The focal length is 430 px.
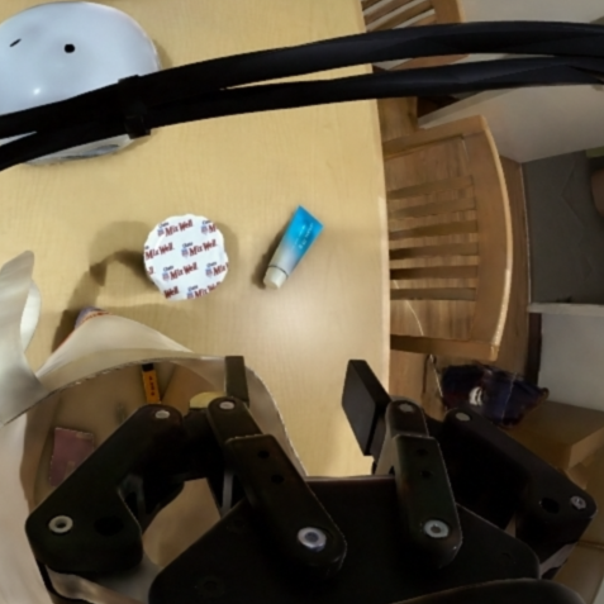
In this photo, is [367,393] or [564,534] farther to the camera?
[367,393]

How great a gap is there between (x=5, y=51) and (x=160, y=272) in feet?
1.028

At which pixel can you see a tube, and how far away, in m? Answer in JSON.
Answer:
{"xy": [296, 236], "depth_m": 0.609}

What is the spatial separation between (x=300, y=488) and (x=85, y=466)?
4.9 centimetres

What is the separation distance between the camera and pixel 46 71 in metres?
0.343

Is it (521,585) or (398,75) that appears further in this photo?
(398,75)

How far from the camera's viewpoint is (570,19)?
1112 mm

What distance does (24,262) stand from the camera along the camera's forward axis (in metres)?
0.253

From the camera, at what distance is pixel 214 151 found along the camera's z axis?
1.862 ft

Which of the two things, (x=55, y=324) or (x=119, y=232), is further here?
(x=119, y=232)

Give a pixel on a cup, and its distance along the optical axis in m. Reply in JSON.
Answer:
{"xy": [170, 251], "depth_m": 0.455}

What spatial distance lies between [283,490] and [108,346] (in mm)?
254

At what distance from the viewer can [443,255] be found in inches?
34.03

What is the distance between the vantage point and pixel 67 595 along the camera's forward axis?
63 mm

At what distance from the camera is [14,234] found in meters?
0.431

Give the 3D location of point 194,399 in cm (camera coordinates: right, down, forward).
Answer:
(-3.4, 3.1, 13.0)

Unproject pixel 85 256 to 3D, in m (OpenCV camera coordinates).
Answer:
(-0.264, -0.061, 0.478)

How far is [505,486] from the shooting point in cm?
11.3

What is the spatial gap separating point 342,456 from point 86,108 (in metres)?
0.693
